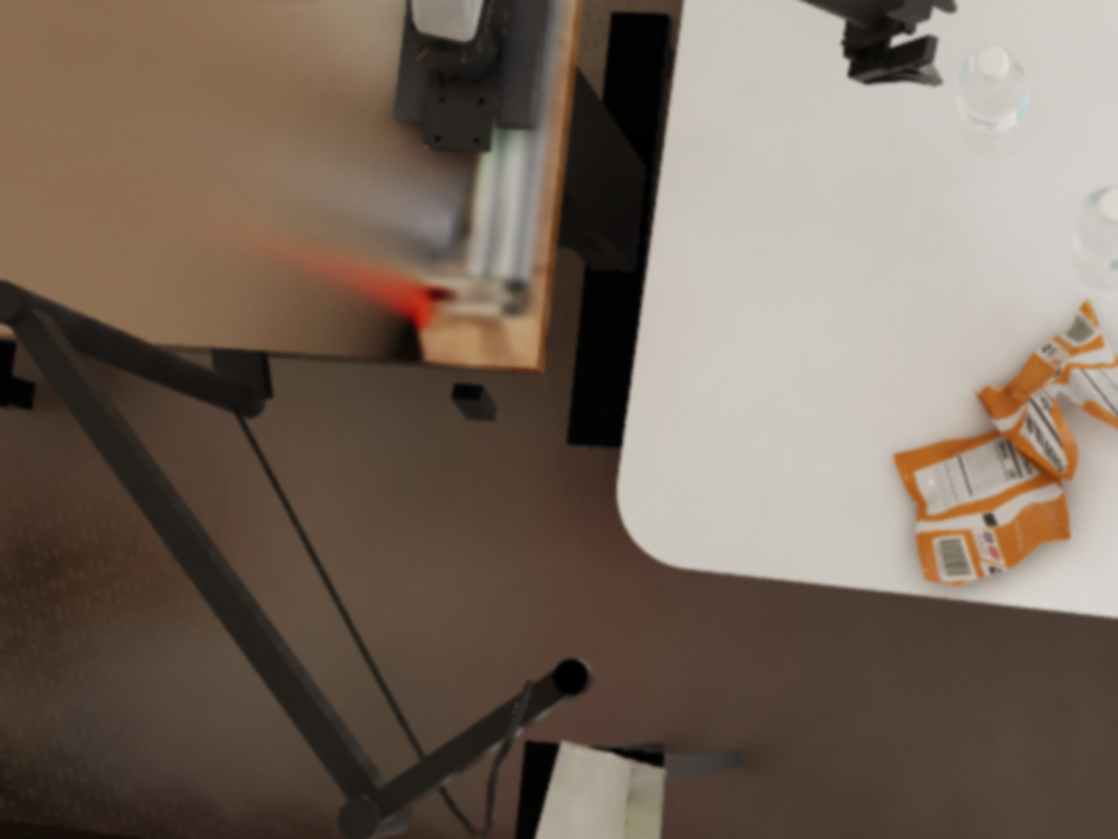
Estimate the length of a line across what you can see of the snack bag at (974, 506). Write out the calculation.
Real span ≈ 13.7 cm
Edges: (915, 522), (1062, 484)
Apparent span = sqrt((1062 - 915)^2 + (522 - 484)^2) = 152 px
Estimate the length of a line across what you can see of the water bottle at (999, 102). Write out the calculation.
Real span ≈ 6.5 cm
Edges: (957, 102), (1029, 102)
Apparent span = 1029 - 957 = 72 px
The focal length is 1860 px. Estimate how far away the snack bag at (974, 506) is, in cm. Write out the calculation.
Distance from the camera = focal length * real span / apparent span = 1860 * 13.7 / 152 = 167.6 cm
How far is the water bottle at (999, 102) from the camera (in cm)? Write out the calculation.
Distance from the camera = focal length * real span / apparent span = 1860 * 6.5 / 72 = 167.9 cm
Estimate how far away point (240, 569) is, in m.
2.610
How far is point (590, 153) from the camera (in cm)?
220.0
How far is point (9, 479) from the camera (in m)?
2.672
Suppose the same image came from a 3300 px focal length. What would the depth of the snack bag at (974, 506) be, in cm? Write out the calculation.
Distance from the camera = focal length * real span / apparent span = 3300 * 13.7 / 152 = 297.4 cm
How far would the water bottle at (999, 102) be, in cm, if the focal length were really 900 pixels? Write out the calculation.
Distance from the camera = focal length * real span / apparent span = 900 * 6.5 / 72 = 81.2 cm
